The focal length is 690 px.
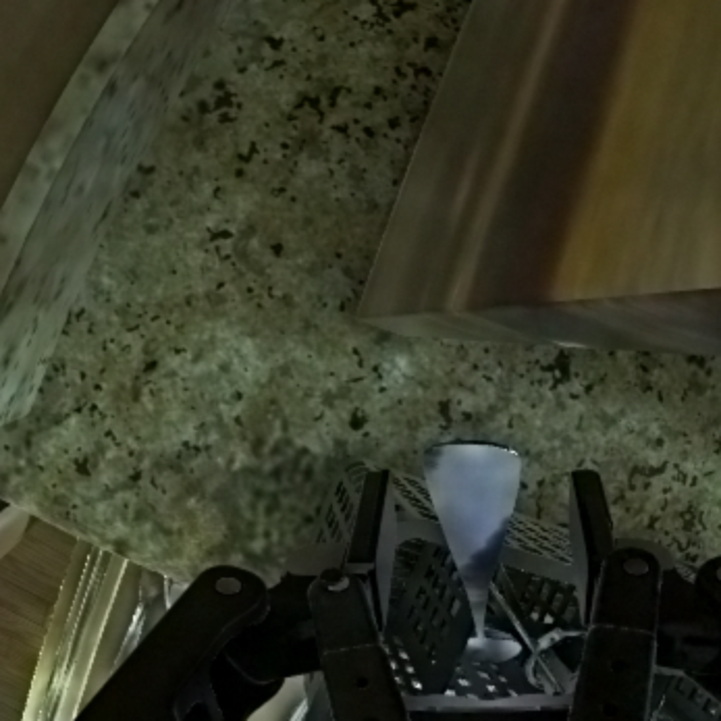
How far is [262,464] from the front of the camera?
350 millimetres

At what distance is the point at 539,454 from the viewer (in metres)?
0.371

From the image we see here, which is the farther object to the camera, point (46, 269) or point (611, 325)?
point (46, 269)

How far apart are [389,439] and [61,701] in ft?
0.983

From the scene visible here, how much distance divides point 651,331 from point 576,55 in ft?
0.226

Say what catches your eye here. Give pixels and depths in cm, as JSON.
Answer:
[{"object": "silver spoon", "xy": [460, 495], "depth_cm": 18.5}]

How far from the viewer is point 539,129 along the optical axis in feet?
0.455

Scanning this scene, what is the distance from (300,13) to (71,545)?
1.159 metres

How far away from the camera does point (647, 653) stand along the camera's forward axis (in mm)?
99

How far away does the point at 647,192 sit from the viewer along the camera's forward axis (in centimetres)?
8.1

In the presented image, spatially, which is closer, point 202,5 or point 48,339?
point 202,5

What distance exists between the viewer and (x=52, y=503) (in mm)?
336

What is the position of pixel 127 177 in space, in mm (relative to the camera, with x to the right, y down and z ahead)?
(-117, -88, 320)

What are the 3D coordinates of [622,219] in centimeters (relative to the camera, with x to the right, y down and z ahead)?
(3.5, -1.9, 8.7)

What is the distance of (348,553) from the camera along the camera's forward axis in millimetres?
143

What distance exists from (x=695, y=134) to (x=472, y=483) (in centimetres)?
12.2

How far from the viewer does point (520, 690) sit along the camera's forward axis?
30.9cm

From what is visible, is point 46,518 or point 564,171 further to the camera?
point 46,518
